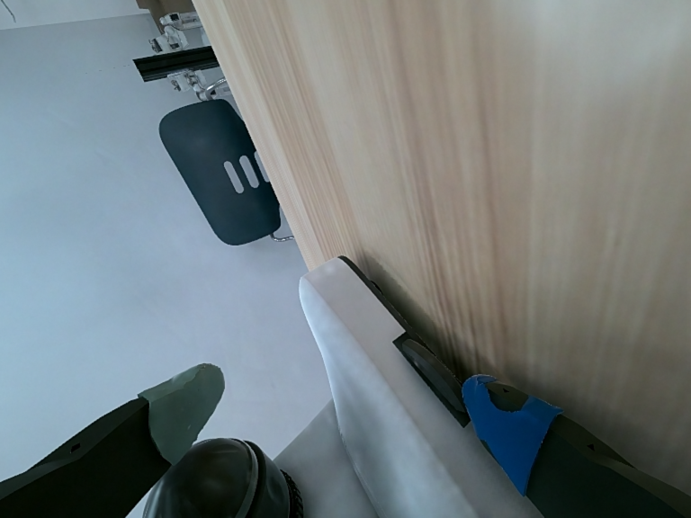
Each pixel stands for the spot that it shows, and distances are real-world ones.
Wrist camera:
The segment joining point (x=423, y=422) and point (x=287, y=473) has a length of 10 cm.
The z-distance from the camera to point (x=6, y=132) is 107 cm.
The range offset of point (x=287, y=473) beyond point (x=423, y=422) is 5 cm.
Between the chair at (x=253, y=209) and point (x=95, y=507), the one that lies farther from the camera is the chair at (x=253, y=209).
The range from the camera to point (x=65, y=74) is 125 cm.
